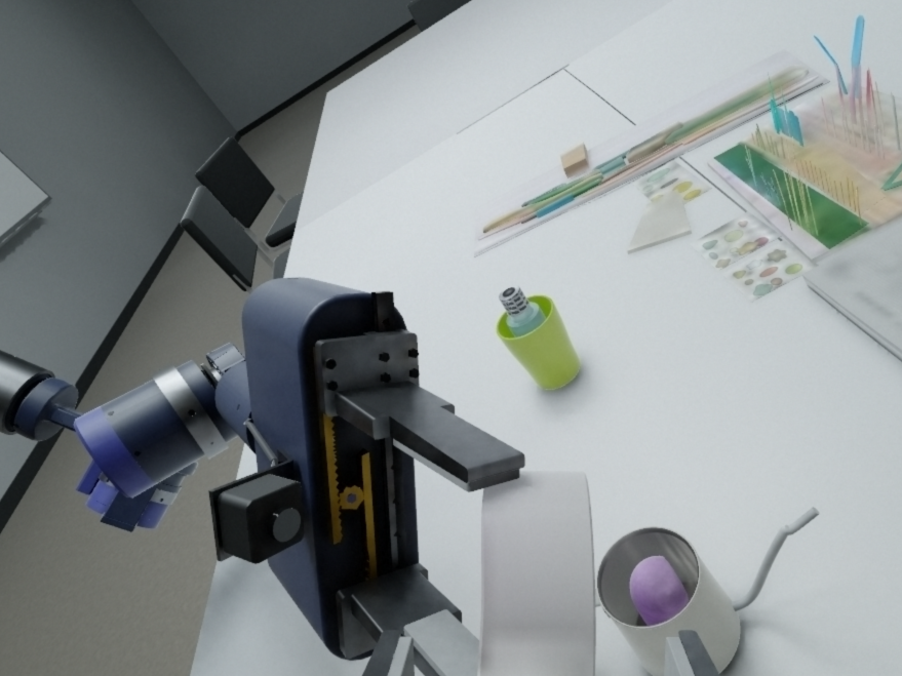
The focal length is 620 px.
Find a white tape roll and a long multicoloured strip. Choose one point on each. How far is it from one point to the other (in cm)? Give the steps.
White tape roll: at (554, 521), depth ≈ 16.2 cm
Long multicoloured strip: at (517, 212), depth ≈ 108.2 cm
Gap across the image ≈ 31.8 cm
Depth gap = 108.2 - 16.2 = 92.0 cm
Distance = sqrt(gap across the image^2 + depth gap^2) = sqrt(31.8^2 + 92.0^2) = 97.3 cm
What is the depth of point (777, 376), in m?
0.584
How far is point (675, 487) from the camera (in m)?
0.552
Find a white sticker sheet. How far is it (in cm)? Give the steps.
Position in the image: (728, 250)
Opposite edges: (703, 257), (764, 223)
Size in the image = sqrt((764 - 703)^2 + (257 - 223)^2) = 70 px
Physical size ≈ 8.2 cm
Depth = focal length * physical size / size in the image = 620 * 8.2 / 70 = 72.6 cm
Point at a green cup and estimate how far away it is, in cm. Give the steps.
Position in the image: (543, 344)
Opposite edges: (516, 359), (566, 328)
Size in the image = sqrt((566 - 516)^2 + (359 - 328)^2) = 59 px
Physical size ≈ 6.6 cm
Depth = focal length * physical size / size in the image = 620 * 6.6 / 59 = 69.4 cm
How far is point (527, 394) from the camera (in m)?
0.738
